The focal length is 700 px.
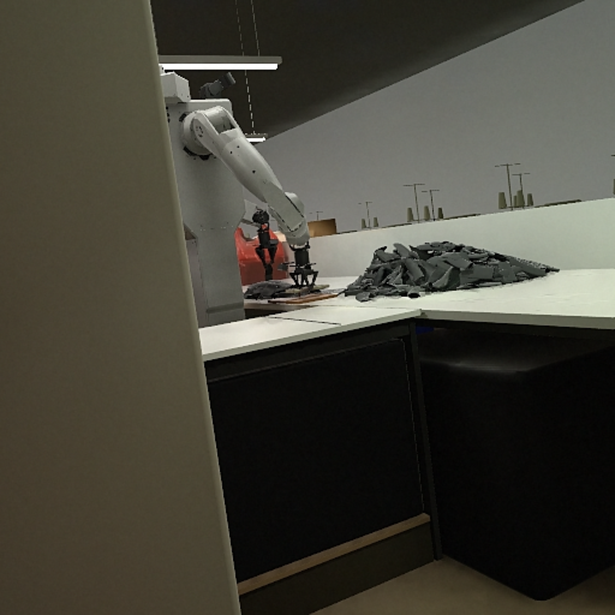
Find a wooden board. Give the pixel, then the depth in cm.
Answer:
(297, 300), 269.0 cm

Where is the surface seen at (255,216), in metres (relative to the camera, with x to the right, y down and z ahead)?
(-0.247, -0.429, 3.289)

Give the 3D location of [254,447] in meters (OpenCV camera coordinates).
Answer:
(-0.137, 0.358, 1.778)

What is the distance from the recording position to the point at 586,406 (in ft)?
5.93

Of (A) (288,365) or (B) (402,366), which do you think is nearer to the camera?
(A) (288,365)

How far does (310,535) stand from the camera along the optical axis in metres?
1.86

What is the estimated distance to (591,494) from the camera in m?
1.82

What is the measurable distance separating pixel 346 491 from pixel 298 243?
1.07m

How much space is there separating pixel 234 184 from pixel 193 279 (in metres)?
0.39

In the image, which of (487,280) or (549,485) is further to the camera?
(487,280)

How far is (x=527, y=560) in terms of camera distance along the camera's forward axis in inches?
69.44

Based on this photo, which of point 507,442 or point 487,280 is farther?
point 487,280

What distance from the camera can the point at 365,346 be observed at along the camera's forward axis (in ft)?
6.39

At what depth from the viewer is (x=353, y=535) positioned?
192.6cm

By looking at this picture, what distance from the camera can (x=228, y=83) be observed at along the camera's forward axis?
8.498 feet

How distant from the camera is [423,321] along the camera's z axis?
6.992 feet

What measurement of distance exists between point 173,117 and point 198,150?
0.15m

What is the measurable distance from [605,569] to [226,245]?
63.60 inches
